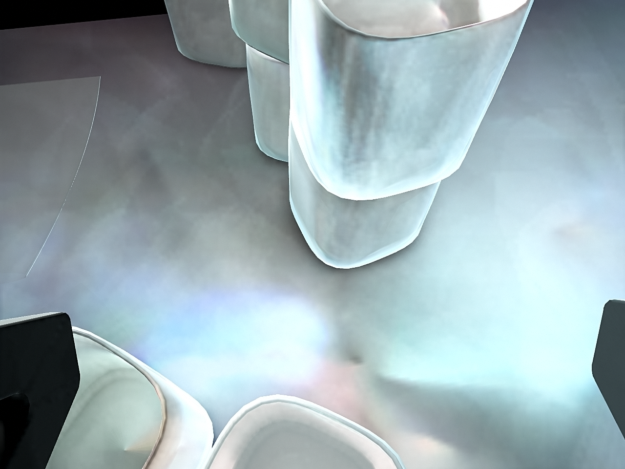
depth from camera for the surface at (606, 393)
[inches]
I'd estimate 3.1 inches.
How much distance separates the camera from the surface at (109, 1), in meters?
I'd say 1.376 meters.
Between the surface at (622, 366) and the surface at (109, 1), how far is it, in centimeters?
Estimated: 158.9 centimeters.
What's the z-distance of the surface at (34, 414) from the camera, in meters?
Somewhere near 0.072 meters.
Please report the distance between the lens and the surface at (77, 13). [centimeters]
Roughly 139.6 centimeters from the viewpoint.
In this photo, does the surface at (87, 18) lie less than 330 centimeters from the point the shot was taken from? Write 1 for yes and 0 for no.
1
